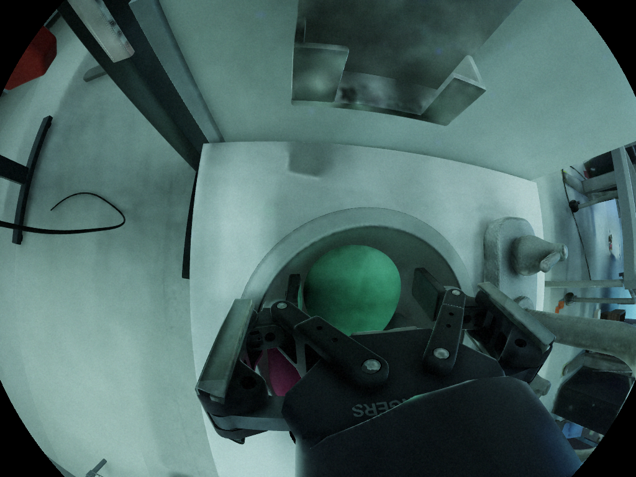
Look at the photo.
Tell me how far into the scene the grey panel at (162, 39) sits, measured from the camera. -> I'd say 5.2 centimeters.
Depth estimate for the spot at (121, 131), please. -> It's 55.4 centimeters away.
How far is the toy tap knob at (545, 253) from the grey panel at (162, 39)? -> About 22.8 centimeters apart.
The spot at (518, 241) and the toy tap knob at (545, 253): which of them is farther from the lens? -> The spot at (518, 241) is further away.
Is the distance from the camera to the spot at (504, 246) smaller than the distance from the camera to the spot at (581, 292)? Reply YES or NO. -> YES
Depth reading at the spot at (140, 241)? -> Somewhere near 53.4 centimeters.
